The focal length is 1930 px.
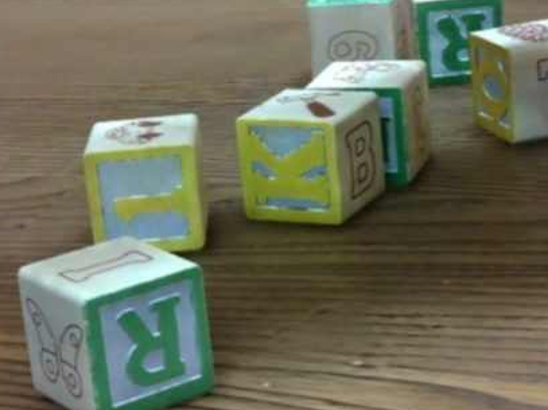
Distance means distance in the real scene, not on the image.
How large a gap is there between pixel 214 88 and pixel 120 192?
0.181 metres

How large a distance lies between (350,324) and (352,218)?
0.080 metres

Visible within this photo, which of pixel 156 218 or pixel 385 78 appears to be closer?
pixel 156 218

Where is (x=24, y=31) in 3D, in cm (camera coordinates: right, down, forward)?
(-10.5, -7.3, 81.2)

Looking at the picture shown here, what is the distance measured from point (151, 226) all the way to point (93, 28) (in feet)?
0.998

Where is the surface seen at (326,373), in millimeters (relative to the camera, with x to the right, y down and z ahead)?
(12, 37, 427)

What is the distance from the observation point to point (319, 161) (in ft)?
1.702

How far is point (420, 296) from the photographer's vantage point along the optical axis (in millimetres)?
466

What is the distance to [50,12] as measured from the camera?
0.845 m

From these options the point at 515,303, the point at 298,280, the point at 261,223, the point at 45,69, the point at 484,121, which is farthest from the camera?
the point at 45,69

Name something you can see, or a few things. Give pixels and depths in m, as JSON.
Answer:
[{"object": "cube", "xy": [166, 196], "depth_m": 0.509}]

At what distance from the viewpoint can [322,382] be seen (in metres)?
0.422

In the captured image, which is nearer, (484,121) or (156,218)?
(156,218)

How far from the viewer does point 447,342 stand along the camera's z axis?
43.7cm

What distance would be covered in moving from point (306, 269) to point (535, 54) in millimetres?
122

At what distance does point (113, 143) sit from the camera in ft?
1.679

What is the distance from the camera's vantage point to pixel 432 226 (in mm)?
516

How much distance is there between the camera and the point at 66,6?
0.856 metres
